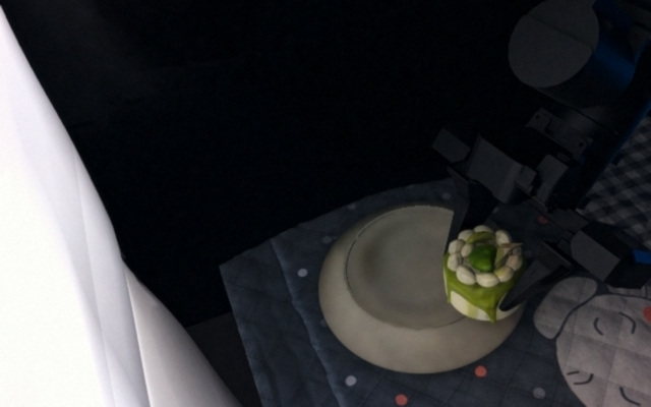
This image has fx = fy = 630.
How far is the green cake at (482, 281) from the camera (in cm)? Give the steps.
Physical span ≈ 7.4 cm
Opposite edges: (478, 319), (489, 228)
Apparent span = √((489 - 478)² + (319 - 228)²) = 92 px
Depth = focal length × physical span / apparent span = 630 × 7.4 / 92 = 50.7 cm
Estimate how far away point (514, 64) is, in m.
0.396
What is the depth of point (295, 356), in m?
0.568
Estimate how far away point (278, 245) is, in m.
0.662
